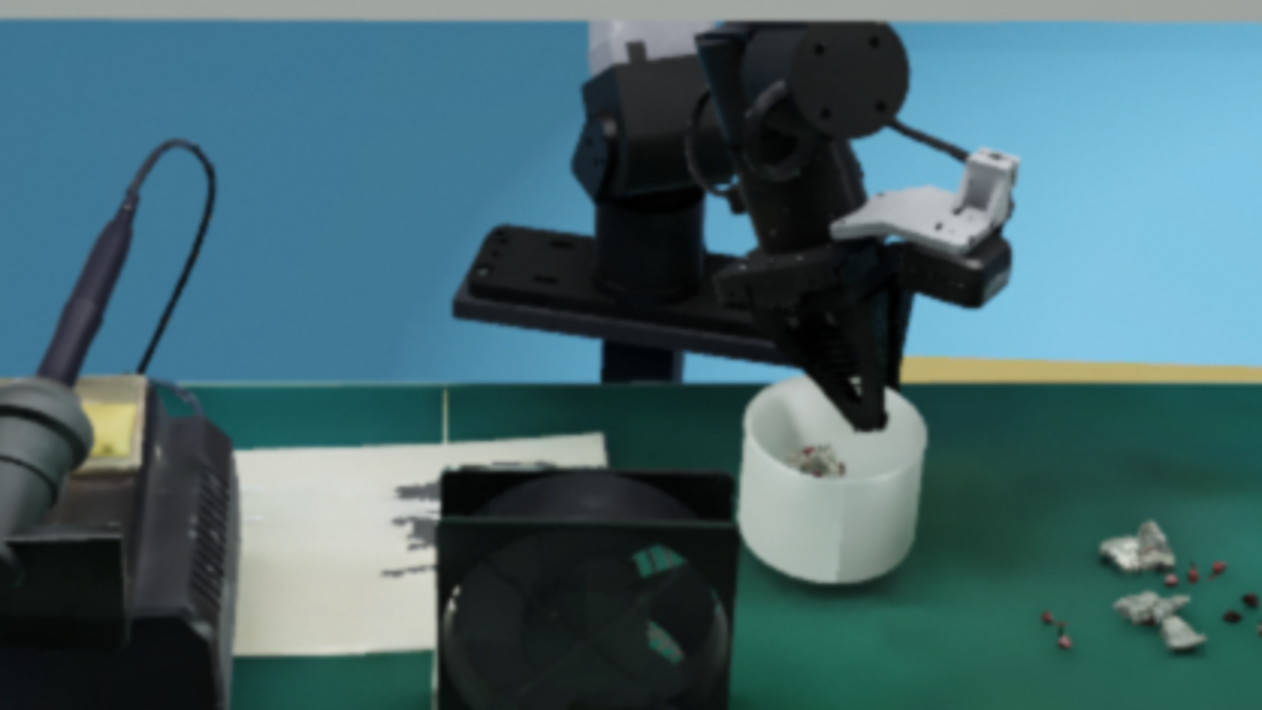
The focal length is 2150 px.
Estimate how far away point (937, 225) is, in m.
0.973
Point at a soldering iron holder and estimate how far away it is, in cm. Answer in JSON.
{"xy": [49, 509], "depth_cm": 86.0}
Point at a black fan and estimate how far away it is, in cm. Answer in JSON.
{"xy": [550, 639], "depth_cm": 89.4}
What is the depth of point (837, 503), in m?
0.987
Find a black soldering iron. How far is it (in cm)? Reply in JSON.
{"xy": [58, 358], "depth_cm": 89.9}
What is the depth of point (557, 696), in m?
0.922
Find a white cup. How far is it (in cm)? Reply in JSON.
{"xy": [798, 509], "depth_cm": 99.5}
